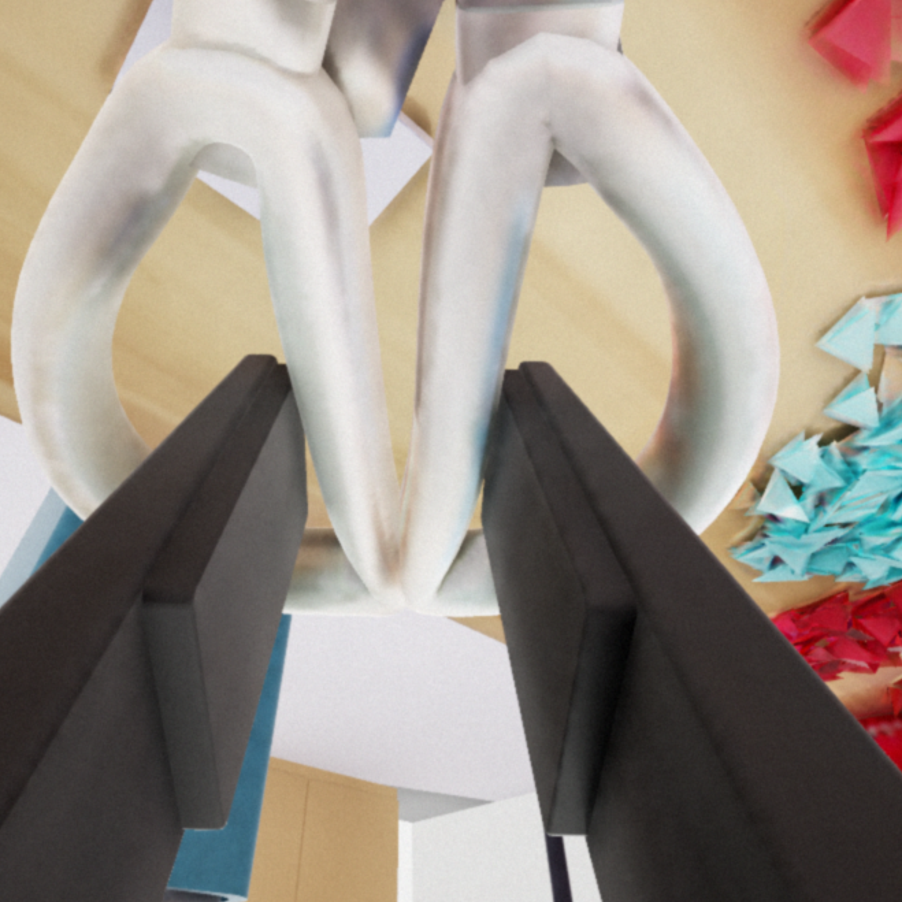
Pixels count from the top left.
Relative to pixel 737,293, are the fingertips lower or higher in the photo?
Lower.
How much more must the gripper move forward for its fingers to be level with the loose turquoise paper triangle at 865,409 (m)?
Around 0.111 m.
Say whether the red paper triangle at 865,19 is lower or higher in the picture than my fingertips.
Higher.
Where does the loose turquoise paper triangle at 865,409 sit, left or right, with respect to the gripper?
Right.
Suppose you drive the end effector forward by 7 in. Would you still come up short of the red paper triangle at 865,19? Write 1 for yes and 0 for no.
0
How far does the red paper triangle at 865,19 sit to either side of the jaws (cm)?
Right: 9.8 cm.
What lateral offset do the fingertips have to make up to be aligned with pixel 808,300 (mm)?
Right: 121 mm.
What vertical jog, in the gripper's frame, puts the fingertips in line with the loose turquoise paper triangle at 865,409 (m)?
Down: 0.046 m.
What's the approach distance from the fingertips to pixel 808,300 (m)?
Around 0.103 m.
